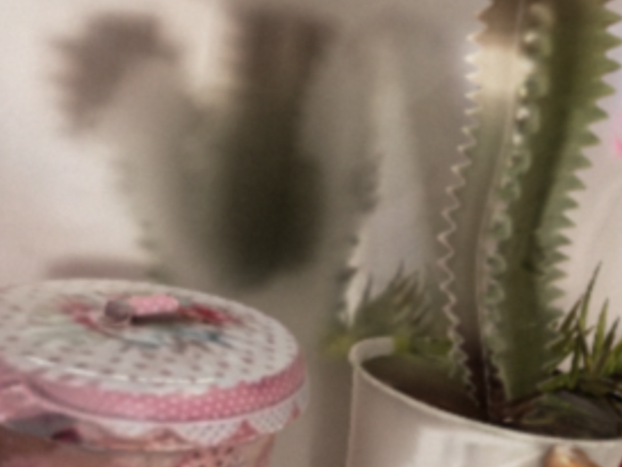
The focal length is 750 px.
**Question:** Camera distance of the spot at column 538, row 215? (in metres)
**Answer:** 0.248 m

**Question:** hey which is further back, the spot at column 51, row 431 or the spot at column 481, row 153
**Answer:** The spot at column 481, row 153

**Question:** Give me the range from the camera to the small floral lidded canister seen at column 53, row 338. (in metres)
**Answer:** 0.224 m

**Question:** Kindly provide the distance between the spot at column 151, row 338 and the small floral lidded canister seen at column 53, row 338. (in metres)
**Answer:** 0.028 m

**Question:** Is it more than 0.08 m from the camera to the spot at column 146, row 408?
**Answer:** Yes

